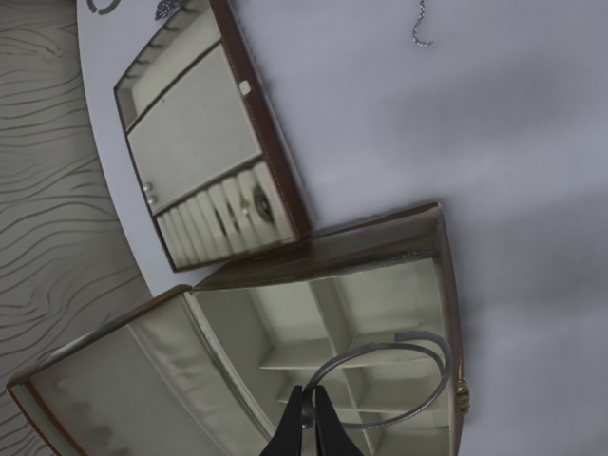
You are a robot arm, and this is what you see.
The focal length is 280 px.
The camera's distance to the brown jewelry tray near <201, 89> is greater than its distance to the silver bangle near <309, 387> by 78 mm.
The point at <506, 239> appears at a camera distance of 146 mm.
Between the point at <172, 35> and the point at <541, 281>, the one that comes first in depth is the point at <541, 281>.
